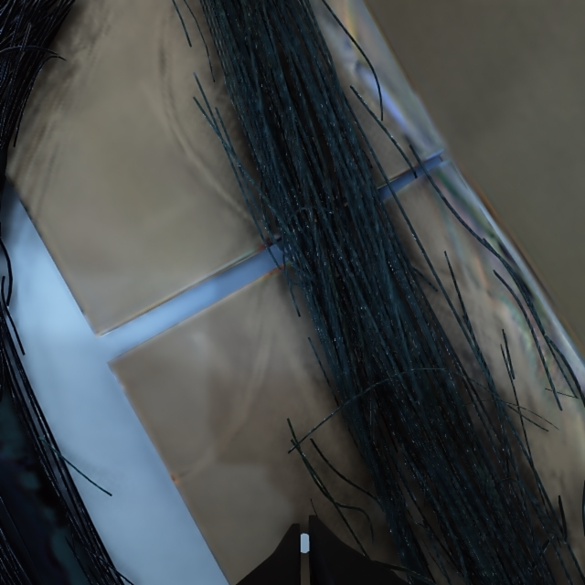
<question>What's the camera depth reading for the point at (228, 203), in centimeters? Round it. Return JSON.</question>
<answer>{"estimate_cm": 13}</answer>
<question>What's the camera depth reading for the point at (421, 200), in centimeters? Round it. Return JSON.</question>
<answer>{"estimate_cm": 13}</answer>
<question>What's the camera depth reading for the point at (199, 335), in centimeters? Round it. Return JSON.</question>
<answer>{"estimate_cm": 13}</answer>
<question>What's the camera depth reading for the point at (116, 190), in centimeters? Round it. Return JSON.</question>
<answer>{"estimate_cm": 13}</answer>
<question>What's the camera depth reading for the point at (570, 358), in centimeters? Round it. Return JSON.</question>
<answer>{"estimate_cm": 13}</answer>
